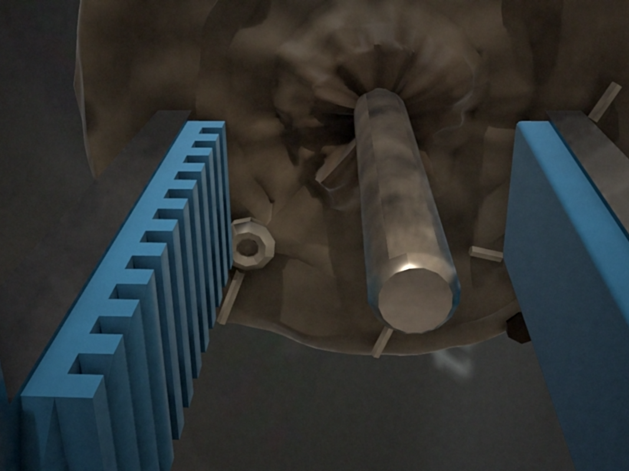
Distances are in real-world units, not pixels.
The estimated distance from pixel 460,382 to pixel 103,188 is 13 cm.
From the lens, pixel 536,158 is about 7 cm away.
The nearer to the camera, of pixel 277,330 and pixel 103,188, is pixel 103,188.
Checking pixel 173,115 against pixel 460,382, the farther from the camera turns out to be pixel 460,382.
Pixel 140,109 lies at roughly 11 cm from the camera.
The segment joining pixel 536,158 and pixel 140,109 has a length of 6 cm.
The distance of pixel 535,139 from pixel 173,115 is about 4 cm.
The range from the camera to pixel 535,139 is 8 cm.
